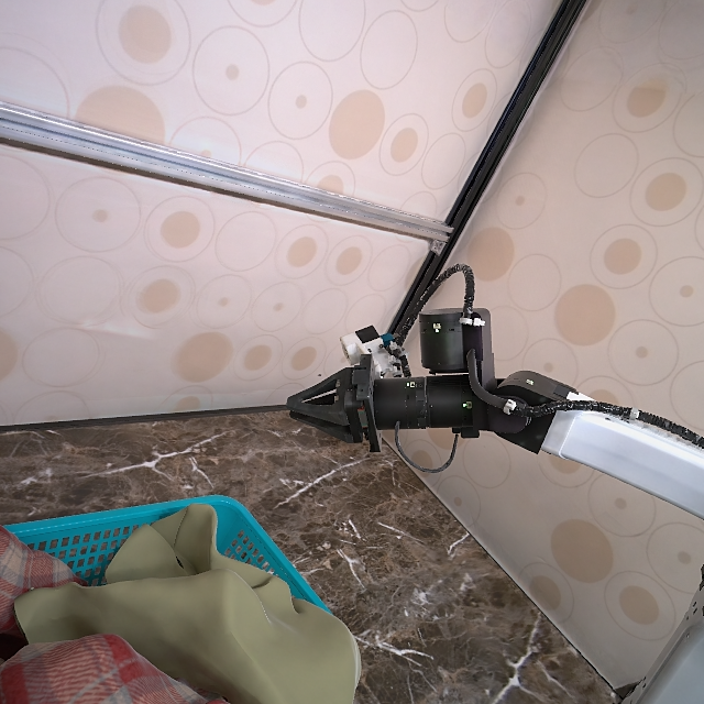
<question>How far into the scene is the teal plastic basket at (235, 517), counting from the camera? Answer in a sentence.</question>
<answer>From where the picture was taken, the teal plastic basket at (235, 517) is about 67.9 cm away.</answer>
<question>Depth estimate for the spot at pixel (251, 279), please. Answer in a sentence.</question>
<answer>The camera is separated from the spot at pixel (251, 279) by 91.0 cm.</answer>
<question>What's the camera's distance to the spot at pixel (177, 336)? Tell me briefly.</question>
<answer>The depth of the spot at pixel (177, 336) is 88.9 cm.</answer>
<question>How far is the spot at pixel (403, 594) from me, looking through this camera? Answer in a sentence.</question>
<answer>Seen from the camera, the spot at pixel (403, 594) lies at a depth of 80.8 cm.</answer>
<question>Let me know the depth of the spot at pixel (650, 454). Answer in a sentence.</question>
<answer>The distance between the lens and the spot at pixel (650, 454) is 49.0 cm.</answer>
